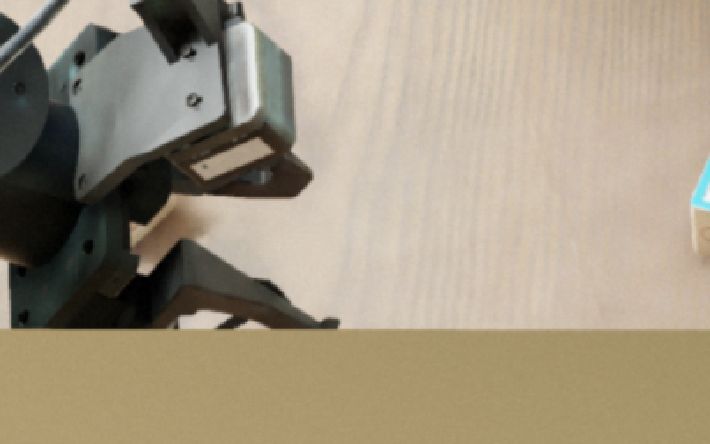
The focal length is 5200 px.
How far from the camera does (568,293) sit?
1.925 m

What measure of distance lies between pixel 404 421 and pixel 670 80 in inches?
38.59

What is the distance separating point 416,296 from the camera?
193.1 cm

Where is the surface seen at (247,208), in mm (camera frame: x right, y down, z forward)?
(-41, -5, 1962)

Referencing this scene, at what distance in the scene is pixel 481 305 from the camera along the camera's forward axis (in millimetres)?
1926

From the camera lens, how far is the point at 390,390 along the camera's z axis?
3.282 ft

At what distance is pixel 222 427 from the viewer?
3.330 ft

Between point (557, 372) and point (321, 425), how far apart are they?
5.1cm

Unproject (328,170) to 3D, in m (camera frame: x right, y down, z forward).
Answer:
(-0.010, -0.020, 1.969)

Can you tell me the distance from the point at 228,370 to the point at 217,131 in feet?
2.333

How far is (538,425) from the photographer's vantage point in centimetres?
100.7

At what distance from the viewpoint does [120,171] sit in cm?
172.1

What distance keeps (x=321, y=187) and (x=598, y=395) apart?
3.183ft

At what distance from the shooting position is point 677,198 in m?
1.946

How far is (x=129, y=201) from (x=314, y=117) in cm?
24.2

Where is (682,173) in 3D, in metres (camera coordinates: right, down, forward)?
(0.123, -0.018, 1.952)

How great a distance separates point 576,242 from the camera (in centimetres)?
193.8

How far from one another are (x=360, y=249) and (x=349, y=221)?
14 mm
